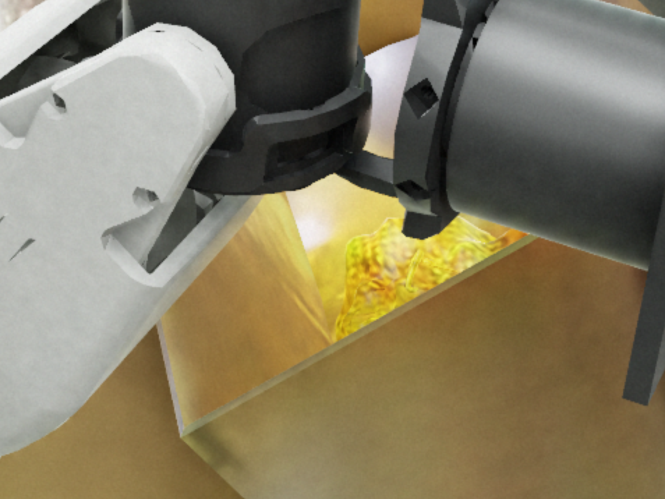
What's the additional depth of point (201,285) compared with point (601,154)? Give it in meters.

0.627 m

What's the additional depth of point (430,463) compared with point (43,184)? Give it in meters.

0.508 m

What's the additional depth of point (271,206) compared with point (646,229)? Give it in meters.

0.918 m

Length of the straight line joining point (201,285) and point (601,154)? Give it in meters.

0.642 m

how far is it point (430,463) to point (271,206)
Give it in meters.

0.404 m

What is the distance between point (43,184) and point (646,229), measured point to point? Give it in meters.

0.144 m

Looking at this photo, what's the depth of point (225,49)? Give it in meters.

0.394 m

